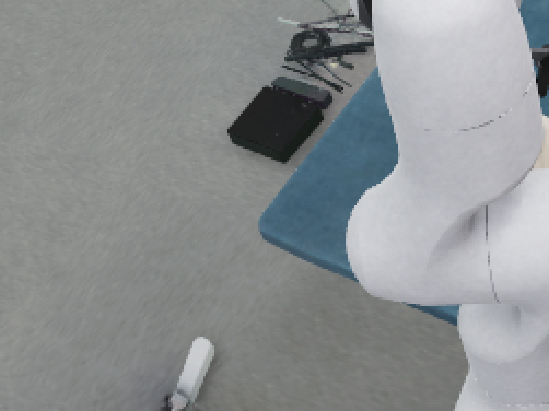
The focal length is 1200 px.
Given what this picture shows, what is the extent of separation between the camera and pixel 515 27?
0.800m

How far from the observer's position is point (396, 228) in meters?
0.958

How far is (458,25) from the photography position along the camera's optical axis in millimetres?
769

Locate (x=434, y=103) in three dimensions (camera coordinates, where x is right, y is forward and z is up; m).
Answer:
(0.111, 0.812, 0.070)

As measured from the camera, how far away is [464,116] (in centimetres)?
81.7

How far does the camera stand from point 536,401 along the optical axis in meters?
1.106

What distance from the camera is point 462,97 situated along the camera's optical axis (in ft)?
2.638

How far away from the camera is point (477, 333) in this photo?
1074 millimetres

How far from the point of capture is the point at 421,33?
77.6 centimetres
